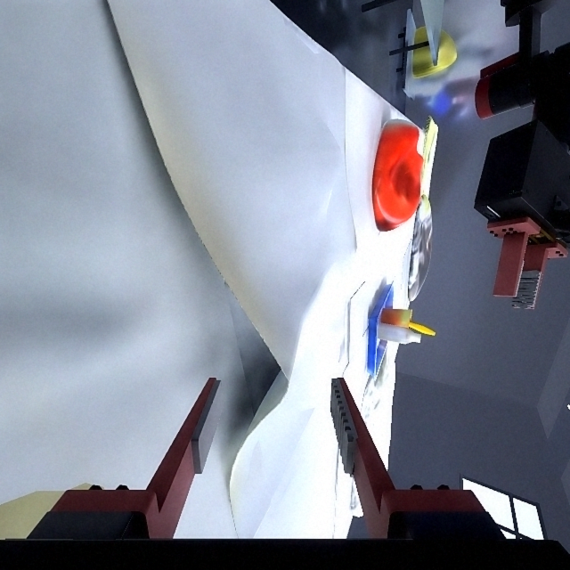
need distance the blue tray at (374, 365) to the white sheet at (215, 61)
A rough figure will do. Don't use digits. Seventy-four centimetres.
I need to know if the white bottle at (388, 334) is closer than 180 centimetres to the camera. Yes.
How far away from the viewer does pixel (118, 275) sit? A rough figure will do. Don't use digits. Fourteen centimetres.
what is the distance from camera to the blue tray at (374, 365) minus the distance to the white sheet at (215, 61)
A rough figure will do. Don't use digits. Fifty-eight centimetres.
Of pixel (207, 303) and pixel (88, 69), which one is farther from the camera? Pixel (207, 303).
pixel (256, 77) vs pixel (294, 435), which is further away Pixel (294, 435).
